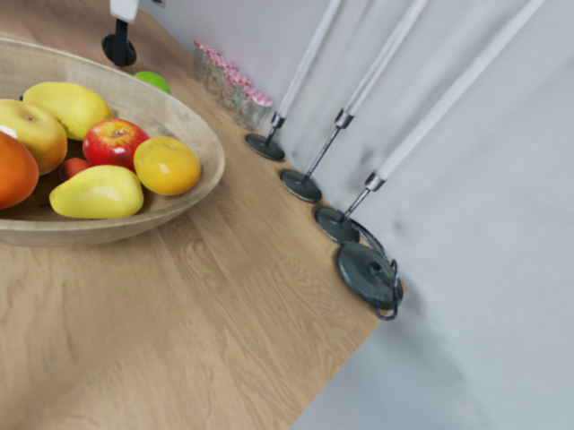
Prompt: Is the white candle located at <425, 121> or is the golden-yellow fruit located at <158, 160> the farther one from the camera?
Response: The white candle.

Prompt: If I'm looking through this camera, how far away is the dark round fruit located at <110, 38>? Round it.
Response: ~21 inches.

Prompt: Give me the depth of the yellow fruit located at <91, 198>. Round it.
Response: ~10 inches.

